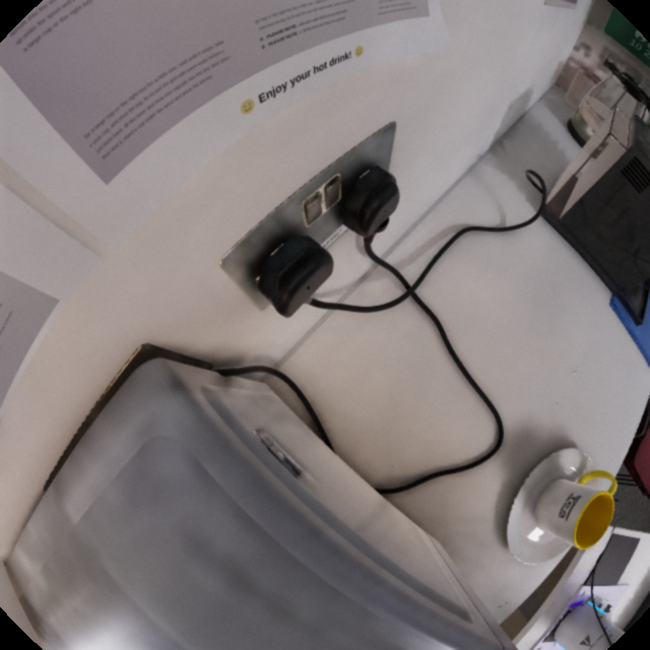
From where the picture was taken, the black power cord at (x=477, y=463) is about 0.320 meters away.
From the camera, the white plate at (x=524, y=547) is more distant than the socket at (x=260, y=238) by 0.124 meters.
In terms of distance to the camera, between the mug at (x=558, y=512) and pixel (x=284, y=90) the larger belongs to the mug at (x=558, y=512).
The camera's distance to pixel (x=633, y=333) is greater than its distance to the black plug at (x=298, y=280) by 0.167 meters.
